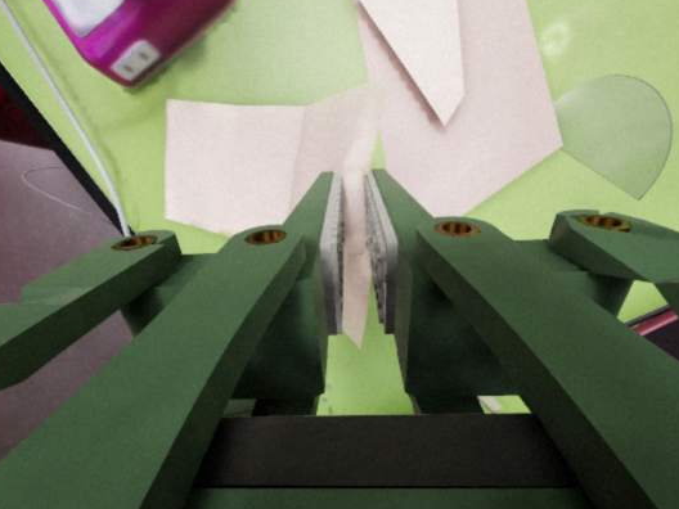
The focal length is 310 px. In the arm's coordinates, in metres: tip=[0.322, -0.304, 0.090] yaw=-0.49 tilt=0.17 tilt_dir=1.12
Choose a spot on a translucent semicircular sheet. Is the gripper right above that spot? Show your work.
Translucent semicircular sheet: at (608, 113)
Going straight down, the gripper lands at: (352, 187)
Gap right in the image: about 0.167 m
Gap up in the image: about 0.037 m
Image right, in the arm's axes = (cos(yaw), sin(yaw)) = (cos(-0.49), sin(-0.49)) = (0.882, -0.471)
Image up, in the arm's axes = (-sin(yaw), cos(yaw)) = (0.471, 0.882)
Move = gap right * image right + gap up * image up = 0.167 * (0.882, -0.471) + 0.037 * (0.471, 0.882) = (0.165, -0.046) m
Target = tip + move = (0.322, -0.304) + (0.165, -0.046) = (0.487, -0.350) m
Distance to move = sqrt(0.165^2 + (-0.046)^2) = 0.171 m
Lined up (within 0.02 m)? 0.171 >= 0.02, so no
